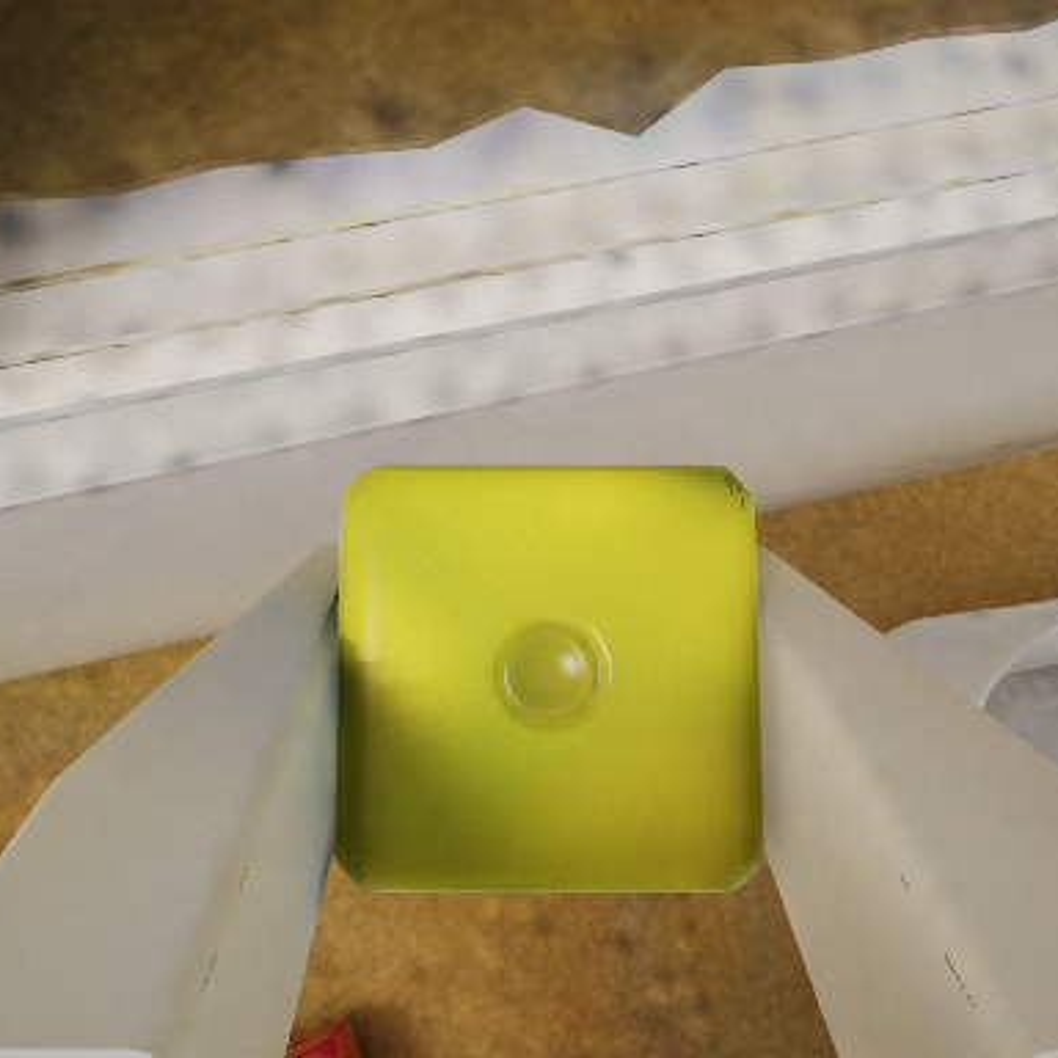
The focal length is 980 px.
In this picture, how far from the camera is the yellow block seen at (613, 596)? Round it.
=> Approximately 8 cm
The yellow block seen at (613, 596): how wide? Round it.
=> Approximately 3 cm
